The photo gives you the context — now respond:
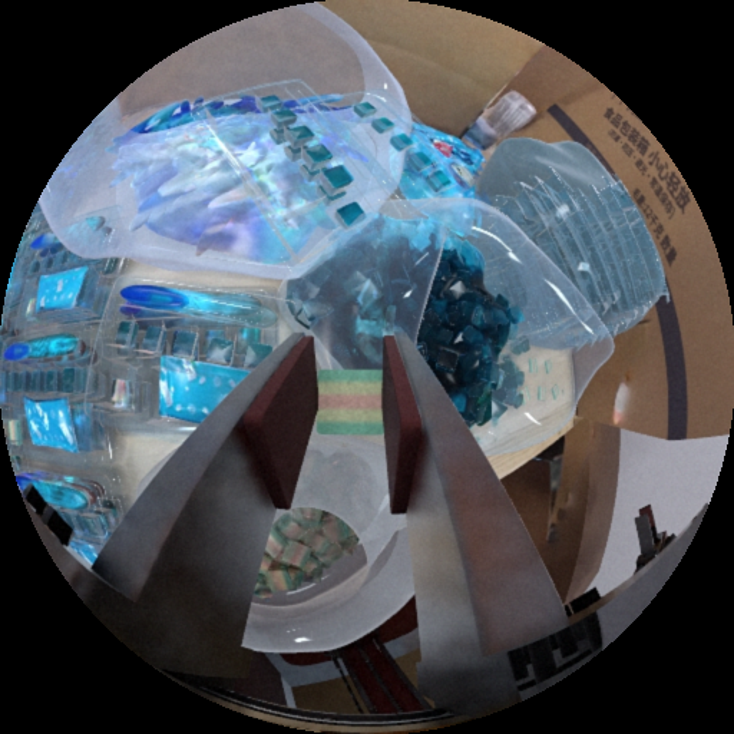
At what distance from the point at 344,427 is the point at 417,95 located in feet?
1.833

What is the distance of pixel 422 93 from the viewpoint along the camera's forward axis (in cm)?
26.1

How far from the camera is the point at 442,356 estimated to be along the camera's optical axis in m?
0.203

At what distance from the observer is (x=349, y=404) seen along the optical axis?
7.8 cm

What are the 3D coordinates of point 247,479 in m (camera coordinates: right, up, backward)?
(-0.018, -0.017, -0.033)

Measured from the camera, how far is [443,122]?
326 mm

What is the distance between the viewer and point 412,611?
59.8cm

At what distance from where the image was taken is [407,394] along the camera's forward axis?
4.1cm

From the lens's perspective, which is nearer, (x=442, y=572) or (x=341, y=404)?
(x=442, y=572)

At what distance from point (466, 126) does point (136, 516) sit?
2.100 feet

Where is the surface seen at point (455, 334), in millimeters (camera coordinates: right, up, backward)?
(78, 29, -215)

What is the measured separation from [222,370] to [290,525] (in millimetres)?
131

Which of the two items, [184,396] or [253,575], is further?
[184,396]

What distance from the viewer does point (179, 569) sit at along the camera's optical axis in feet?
0.047

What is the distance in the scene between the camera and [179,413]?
0.131m

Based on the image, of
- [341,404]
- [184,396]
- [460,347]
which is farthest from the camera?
[460,347]

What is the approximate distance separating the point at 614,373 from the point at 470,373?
1.286 feet
